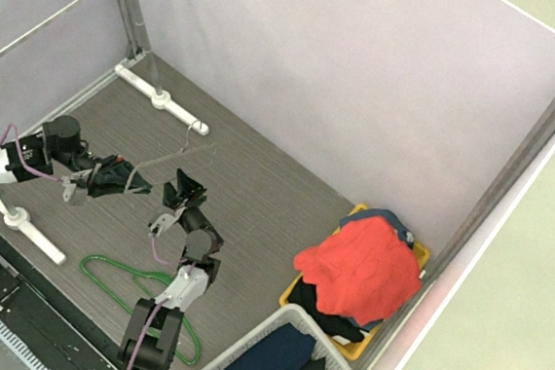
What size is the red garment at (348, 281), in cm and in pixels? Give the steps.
Real span ≈ 27.5 cm
Edges: (316, 302), (407, 246)
Apparent span = √((407 - 316)² + (302 - 246)²) = 107 px
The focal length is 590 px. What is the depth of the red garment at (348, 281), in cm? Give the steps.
Distance from the camera = focal length · real span / apparent span = 590 · 27.5 / 107 = 151.6 cm
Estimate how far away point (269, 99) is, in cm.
164.4
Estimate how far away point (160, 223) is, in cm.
126.9
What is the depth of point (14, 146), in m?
1.212
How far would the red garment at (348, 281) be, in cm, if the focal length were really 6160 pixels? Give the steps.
Distance from the camera = focal length · real span / apparent span = 6160 · 27.5 / 107 = 1583.2 cm
